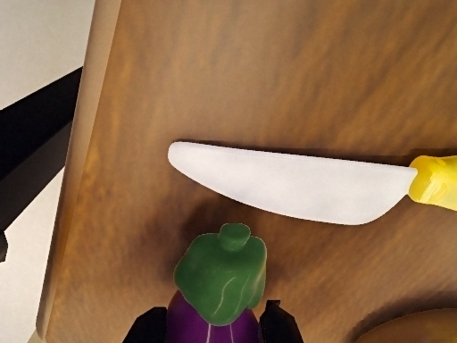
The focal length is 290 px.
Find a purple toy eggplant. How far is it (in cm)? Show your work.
Position in the image: (224, 314)
Edges: (174, 281), (264, 285)
Span in the image = √((264 - 174)² + (285 - 281)²) = 90 px
True span ≈ 2.7 cm
Distance = focal length × true span / span in the image = 290 × 2.7 / 90 = 8.7 cm
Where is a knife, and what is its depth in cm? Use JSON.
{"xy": [337, 183], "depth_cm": 9.0}
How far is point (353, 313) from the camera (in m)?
0.14
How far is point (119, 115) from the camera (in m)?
0.09
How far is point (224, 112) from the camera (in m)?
0.09
